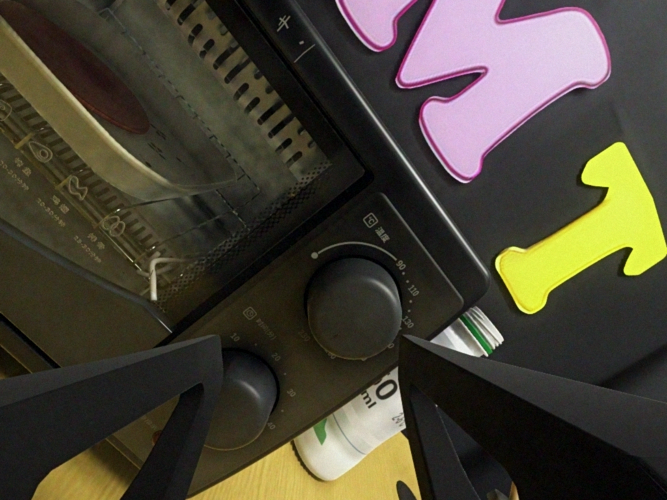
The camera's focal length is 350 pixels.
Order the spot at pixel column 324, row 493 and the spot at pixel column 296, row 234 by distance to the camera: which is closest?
the spot at pixel column 296, row 234

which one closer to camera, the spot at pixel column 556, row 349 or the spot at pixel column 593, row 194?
the spot at pixel column 593, row 194

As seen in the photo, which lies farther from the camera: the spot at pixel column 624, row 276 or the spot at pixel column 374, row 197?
the spot at pixel column 624, row 276

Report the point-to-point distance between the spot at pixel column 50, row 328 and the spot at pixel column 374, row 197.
140 millimeters

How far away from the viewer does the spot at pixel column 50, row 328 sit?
143 millimeters

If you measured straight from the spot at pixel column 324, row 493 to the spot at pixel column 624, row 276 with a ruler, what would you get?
733 millimeters

